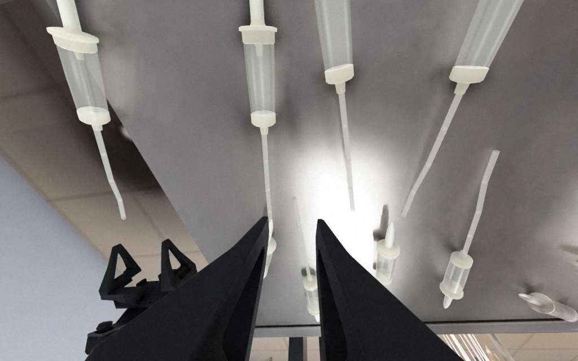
**Find the distance between the surface at 559,233 and the surface at 322,234. In inches, please.**
8.4

**Need depth of the surface at 156,26 from the camera. In inches, please.**
4.0

**For this photo, is the surface at 322,234 or the surface at 189,58 closer to the camera?**
surface at 322,234

**Now find how far the surface at 456,28 is from the surface at 189,58. In inches, please.**
5.3

